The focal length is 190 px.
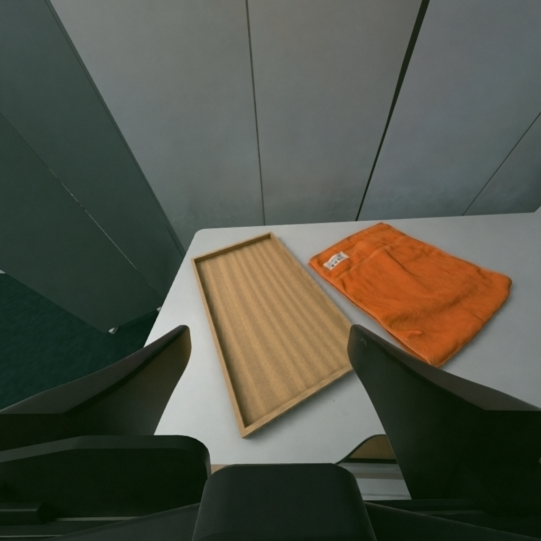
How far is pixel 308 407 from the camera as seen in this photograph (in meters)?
0.312

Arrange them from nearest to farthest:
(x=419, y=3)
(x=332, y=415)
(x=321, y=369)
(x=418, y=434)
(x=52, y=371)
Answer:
(x=418, y=434)
(x=332, y=415)
(x=321, y=369)
(x=419, y=3)
(x=52, y=371)

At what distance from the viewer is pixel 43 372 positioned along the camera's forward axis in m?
1.102

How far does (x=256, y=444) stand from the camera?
285 millimetres

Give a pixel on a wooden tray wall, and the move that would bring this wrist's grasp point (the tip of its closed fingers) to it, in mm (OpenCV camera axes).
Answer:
(239, 421), offset (-47, 186, 165)

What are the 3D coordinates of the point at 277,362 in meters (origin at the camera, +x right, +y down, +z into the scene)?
(0.013, 0.172, 0.355)

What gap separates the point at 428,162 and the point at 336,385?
2.556 ft

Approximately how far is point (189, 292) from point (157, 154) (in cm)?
45.6

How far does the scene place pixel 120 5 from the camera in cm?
39.6

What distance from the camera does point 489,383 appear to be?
0.320 metres

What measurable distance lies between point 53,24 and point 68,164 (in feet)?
1.249

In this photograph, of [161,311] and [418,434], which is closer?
[418,434]

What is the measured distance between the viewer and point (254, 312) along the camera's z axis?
43.1 centimetres

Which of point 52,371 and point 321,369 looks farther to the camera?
point 52,371

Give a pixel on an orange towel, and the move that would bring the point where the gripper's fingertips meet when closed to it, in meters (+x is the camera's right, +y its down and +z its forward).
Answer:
(378, 271), offset (0.280, -0.039, 0.371)

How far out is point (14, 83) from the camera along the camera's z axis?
511 mm

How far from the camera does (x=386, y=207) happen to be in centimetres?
77.8

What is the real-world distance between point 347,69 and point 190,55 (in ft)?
1.304

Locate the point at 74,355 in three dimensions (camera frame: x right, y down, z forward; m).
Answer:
(-1.201, 0.519, 1.160)
